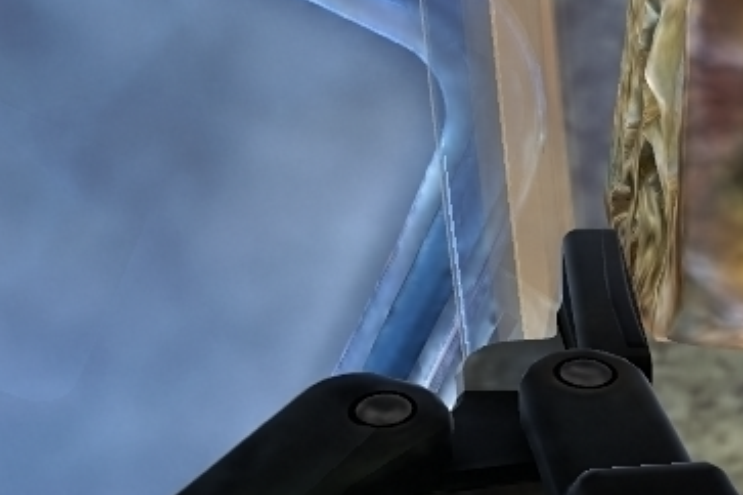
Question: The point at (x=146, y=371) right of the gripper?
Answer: No

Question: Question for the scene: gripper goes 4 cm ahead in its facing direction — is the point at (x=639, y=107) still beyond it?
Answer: Yes

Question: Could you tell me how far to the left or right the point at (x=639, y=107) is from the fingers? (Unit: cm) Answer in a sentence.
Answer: The side offset from the fingertips to the point at (x=639, y=107) works out to 0.7 cm to the left.

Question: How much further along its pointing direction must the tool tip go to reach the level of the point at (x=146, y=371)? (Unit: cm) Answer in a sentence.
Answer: The forward distance from the fingertips along the approach axis to the point at (x=146, y=371) is 7.8 cm.

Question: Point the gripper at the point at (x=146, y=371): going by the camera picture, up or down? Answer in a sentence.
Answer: In my own camera frame, to point at the point at (x=146, y=371) I have to go down.

